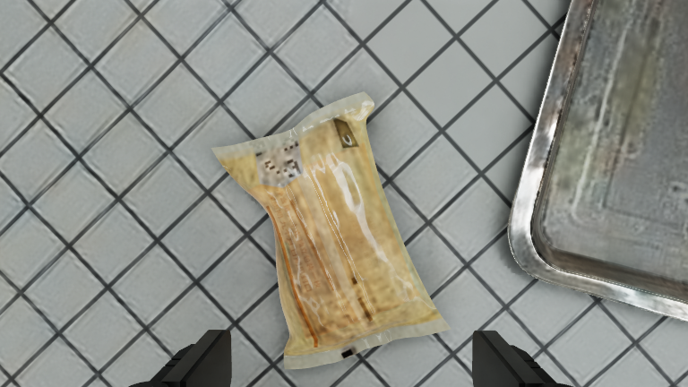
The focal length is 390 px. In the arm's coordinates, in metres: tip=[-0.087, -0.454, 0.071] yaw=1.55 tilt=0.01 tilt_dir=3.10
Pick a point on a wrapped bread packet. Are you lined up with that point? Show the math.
Wrapped bread packet: pixel (322, 175)
Spot straight below the gripper: (351, 286)
Gap right in the image ≈ -0.016 m
Gap up in the image ≈ 0.065 m
Image right, in the arm's axes = (cos(yaw), sin(yaw)) = (cos(1.55), sin(1.55)) = (0.021, 1.000)
Image up, in the arm's axes = (-sin(yaw), cos(yaw)) = (-1.000, 0.021)
Move = gap right × image right + gap up × image up = -0.016 × (0.021, 1.000) + 0.065 × (-1.000, 0.021) = (-0.065, -0.015) m
Target = tip + move = (-0.087, -0.454) + (-0.065, -0.015) = (-0.152, -0.469) m
Distance to move = √((-0.065)² + (-0.015)²) = 0.067 m
Lined up (within 0.02 m)? 0.067 ≥ 0.02, so no
